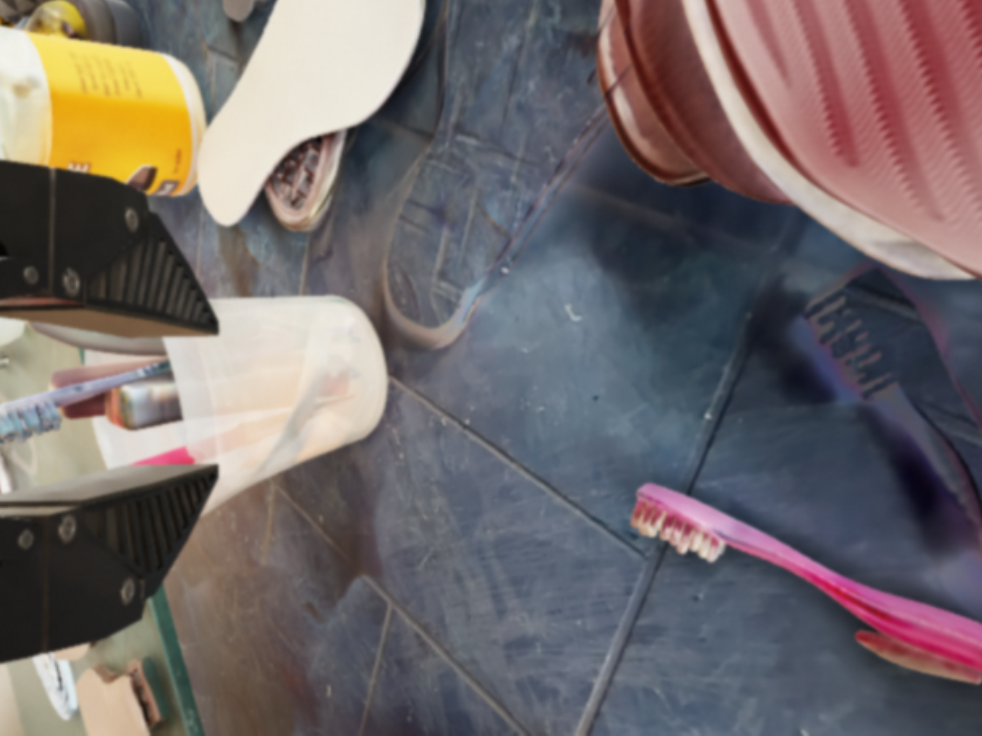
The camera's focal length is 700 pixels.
The forward distance from the fingertips along the gripper's axis to the cream insole at column 327, row 26 is 14.1 cm.
Compared with the fingertips, the pink toothbrush at column 681, row 524 sits off to the side by 15.9 cm to the right.
To aim the arm at the cream insole at column 327, row 26, jog it 0.9 cm to the right and 18.4 cm up.
To point right at the spot at column 675, row 497, the image-frame shift for the gripper is down.
